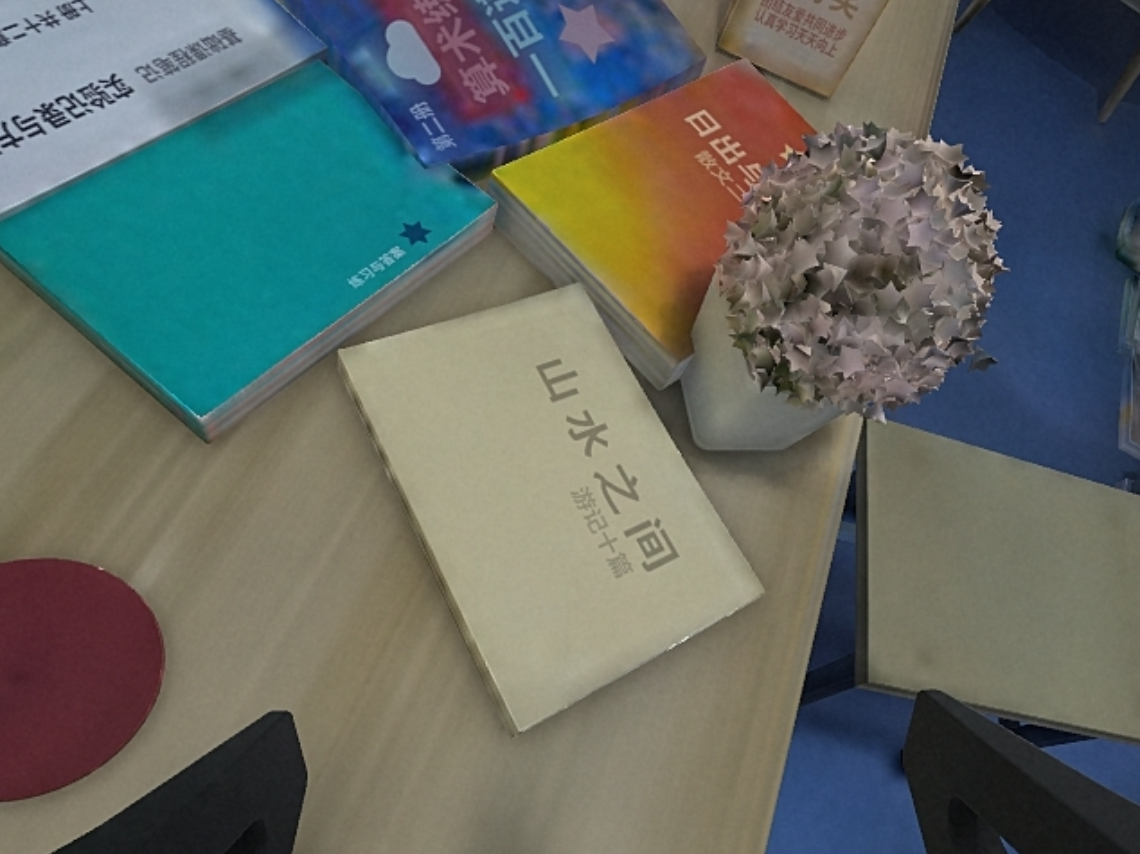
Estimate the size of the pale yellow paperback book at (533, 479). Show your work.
Physical size ≈ 19.2 cm
Edge pixels: (443, 321), (639, 666)
Size in the image = √((639 - 443)² + (666 - 321)²) = 397 px
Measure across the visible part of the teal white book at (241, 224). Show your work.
Physical size ≈ 13.4 cm
Edge pixels: (173, 133), (336, 350)
Size in the image = √((336 - 173)² + (350 - 133)²) = 271 px
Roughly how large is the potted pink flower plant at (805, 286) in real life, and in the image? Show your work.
Physical size ≈ 13.5 cm
Edge pixels: (698, 314), (997, 238)
Size in the image = √((997 - 698)² + (314 - 238)²) = 309 px
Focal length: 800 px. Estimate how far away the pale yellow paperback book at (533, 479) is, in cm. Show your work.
Depth = focal length · physical size / size in the image = 800 · 19.2 / 397 = 38.7 cm
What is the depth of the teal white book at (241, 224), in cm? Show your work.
Depth = focal length · physical size / size in the image = 800 · 13.4 / 271 = 39.6 cm
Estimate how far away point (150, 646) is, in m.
0.31
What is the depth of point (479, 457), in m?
0.37
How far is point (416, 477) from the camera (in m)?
0.36
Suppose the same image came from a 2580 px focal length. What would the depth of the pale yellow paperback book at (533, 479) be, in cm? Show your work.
Depth = focal length · physical size / size in the image = 2580 · 19.2 / 397 = 124.8 cm
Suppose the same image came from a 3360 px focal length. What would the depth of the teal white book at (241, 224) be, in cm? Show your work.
Depth = focal length · physical size / size in the image = 3360 · 13.4 / 271 = 166.1 cm
